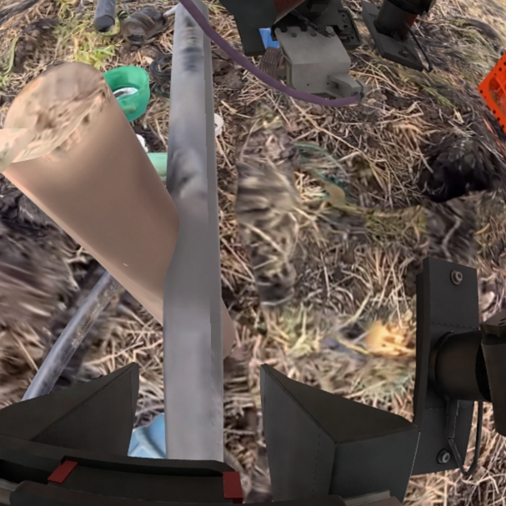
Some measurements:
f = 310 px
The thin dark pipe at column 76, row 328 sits 15 cm from the gripper's fingertips.
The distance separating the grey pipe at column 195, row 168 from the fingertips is 10 cm.
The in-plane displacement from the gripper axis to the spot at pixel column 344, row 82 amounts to 12 cm to the right and 22 cm up.
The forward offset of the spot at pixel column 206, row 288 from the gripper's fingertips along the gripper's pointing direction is 1 cm.
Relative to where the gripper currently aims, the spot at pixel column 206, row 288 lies 0 cm to the right and 5 cm up.
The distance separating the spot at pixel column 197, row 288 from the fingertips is 5 cm.
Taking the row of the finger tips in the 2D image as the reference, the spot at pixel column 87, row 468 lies below it.
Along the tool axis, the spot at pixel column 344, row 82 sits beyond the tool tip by 8 cm.
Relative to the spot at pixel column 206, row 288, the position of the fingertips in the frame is lower.
